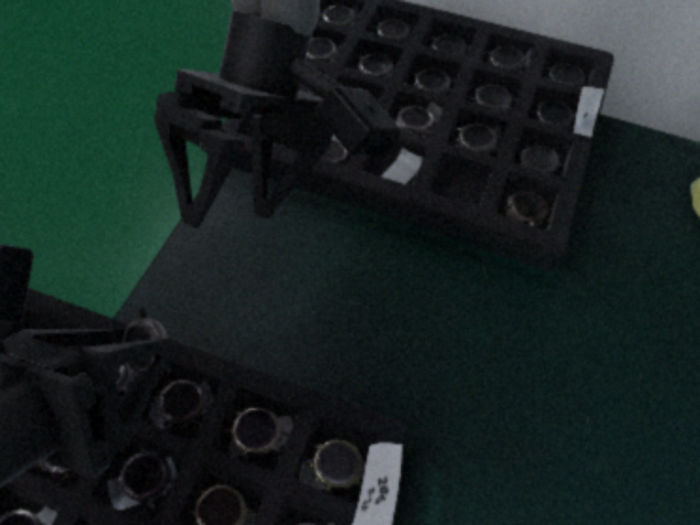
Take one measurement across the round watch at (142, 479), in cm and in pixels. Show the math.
Physical span ≈ 4.0 cm
Endpoints: (133, 500), (155, 452)
Apparent span = sqrt((155 - 133)^2 + (500 - 452)^2) = 53 px
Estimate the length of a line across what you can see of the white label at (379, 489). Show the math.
Physical span ≈ 2.8 cm
Endpoints: (361, 486), (397, 493)
Apparent span = sqrt((397 - 361)^2 + (493 - 486)^2) = 37 px
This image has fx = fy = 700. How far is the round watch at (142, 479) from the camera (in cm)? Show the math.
Distance = focal length * physical span / apparent span = 700 * 4.0 / 53 = 52.8 cm
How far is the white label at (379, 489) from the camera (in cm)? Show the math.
Distance = focal length * physical span / apparent span = 700 * 2.8 / 37 = 53.0 cm
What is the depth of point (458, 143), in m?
0.759
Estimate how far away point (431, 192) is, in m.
0.699
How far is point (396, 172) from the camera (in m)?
0.745
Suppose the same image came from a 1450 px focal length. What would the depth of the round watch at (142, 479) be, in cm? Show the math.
Distance = focal length * physical span / apparent span = 1450 * 4.0 / 53 = 109.4 cm
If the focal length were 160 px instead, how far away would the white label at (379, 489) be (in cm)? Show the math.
Distance = focal length * physical span / apparent span = 160 * 2.8 / 37 = 12.1 cm
